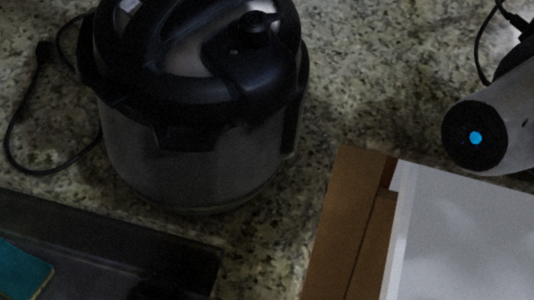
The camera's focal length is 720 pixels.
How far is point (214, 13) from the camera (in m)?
0.751
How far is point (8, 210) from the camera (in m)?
1.015
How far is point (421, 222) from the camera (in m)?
1.033
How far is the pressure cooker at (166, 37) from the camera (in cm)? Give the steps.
Real size ≈ 21.8 cm
Edge pixels: (92, 34), (301, 43)
Size in the image = √((301 - 92)² + (43 - 34)²) = 209 px
Depth = focal length · real size / size in the image = 720 · 21.8 / 209 = 75.1 cm
